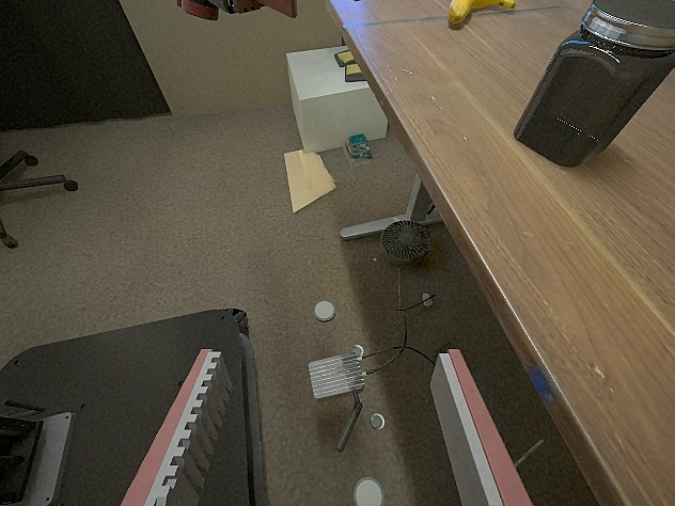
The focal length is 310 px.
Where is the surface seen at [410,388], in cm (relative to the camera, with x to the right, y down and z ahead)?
(24.3, 45.0, 102.6)

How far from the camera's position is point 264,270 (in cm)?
128.7

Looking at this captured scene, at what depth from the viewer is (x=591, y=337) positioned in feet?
0.762

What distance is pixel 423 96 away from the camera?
42.9 centimetres

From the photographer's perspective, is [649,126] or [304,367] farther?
[304,367]

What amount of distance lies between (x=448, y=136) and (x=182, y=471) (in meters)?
0.399

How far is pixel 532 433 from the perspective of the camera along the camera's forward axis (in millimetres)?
950

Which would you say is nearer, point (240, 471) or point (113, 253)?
point (240, 471)

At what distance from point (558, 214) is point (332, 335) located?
3.027ft

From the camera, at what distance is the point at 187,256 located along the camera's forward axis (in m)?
1.327

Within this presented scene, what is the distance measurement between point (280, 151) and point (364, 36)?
1269 mm

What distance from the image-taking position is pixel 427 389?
1024 millimetres

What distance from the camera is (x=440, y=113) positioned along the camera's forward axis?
40.5 cm

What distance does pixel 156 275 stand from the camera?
127.2cm

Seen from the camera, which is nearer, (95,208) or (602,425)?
(602,425)

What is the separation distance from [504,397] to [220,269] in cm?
115.0

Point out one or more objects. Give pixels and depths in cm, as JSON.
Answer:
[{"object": "flat cardboard", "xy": [304, 167], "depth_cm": 164.7}, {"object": "floor fan", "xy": [397, 238], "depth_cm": 128.0}, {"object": "dark translucent jar", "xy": [593, 72], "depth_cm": 27.8}, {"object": "white box", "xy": [314, 104], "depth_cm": 150.1}]

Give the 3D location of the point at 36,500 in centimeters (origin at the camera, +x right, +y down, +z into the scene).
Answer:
(-59.7, 49.0, 61.0)
